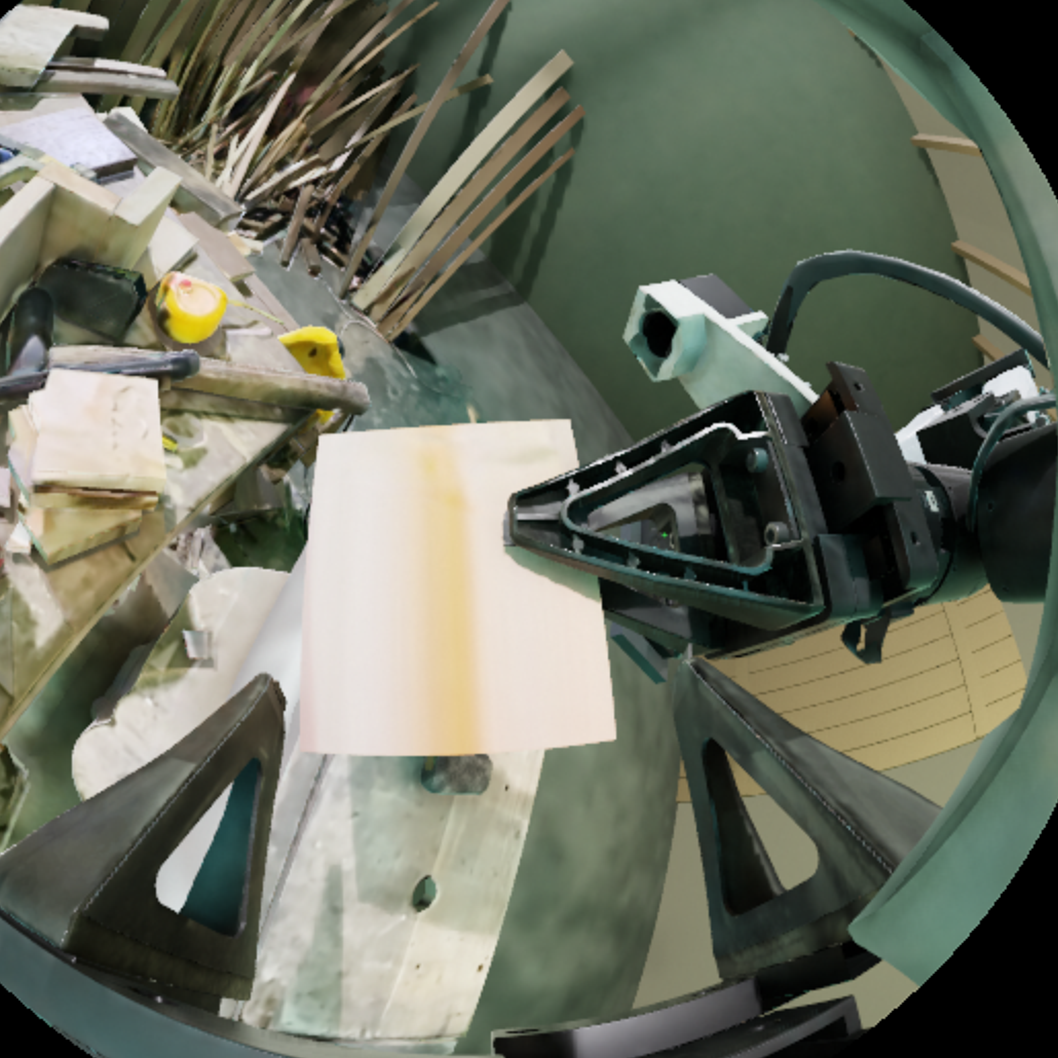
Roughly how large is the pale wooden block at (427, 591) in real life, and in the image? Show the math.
Actual span ≈ 7.2 cm
Edge pixels: (304, 598), (597, 582)
Span in the image = √((597 - 304)² + (598 - 582)²) = 293 px
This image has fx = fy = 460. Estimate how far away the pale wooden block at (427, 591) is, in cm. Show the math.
Distance = focal length · actual span / span in the image = 460 · 7.2 / 293 = 11.3 cm
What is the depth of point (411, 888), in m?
0.156
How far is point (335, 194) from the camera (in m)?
1.453
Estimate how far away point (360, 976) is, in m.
0.118
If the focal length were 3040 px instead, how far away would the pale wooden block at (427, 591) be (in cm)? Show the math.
Distance = focal length · actual span / span in the image = 3040 · 7.2 / 293 = 74.7 cm
